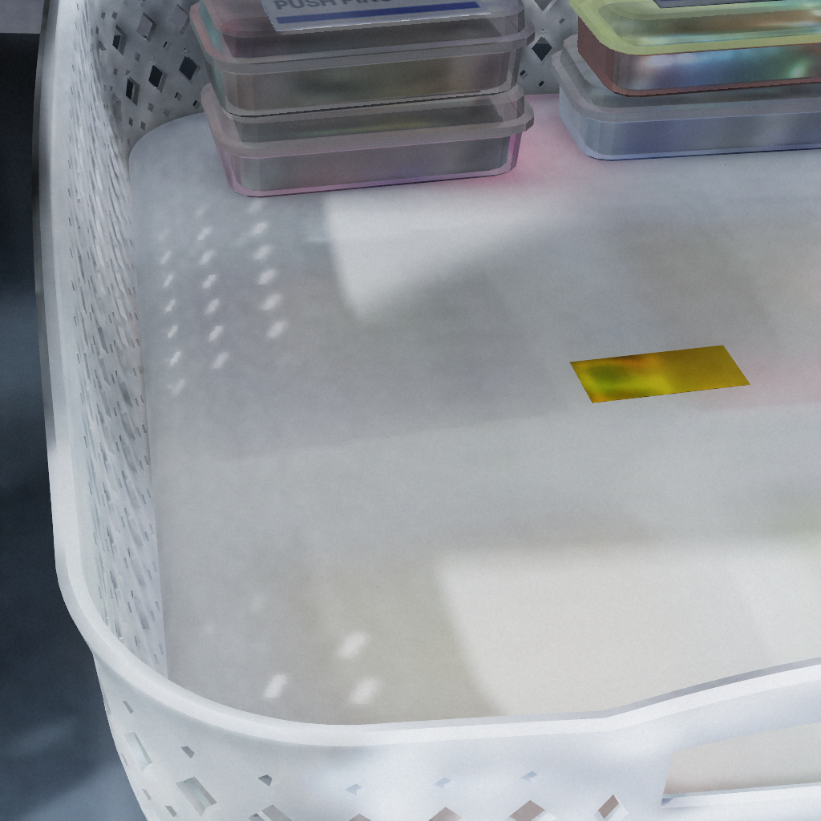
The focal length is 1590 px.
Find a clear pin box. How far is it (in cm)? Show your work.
Pixel: (475, 148)
Endpoints: (214, 140), (520, 138)
Apparent span = sqrt((520 - 214)**2 + (140 - 138)**2) = 306 px
True span ~ 8.8 cm
Depth = focal length * true span / apparent span = 1590 * 8.8 / 306 = 45.7 cm
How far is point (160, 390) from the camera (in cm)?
37.1
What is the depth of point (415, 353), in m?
0.39
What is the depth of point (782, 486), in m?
0.35
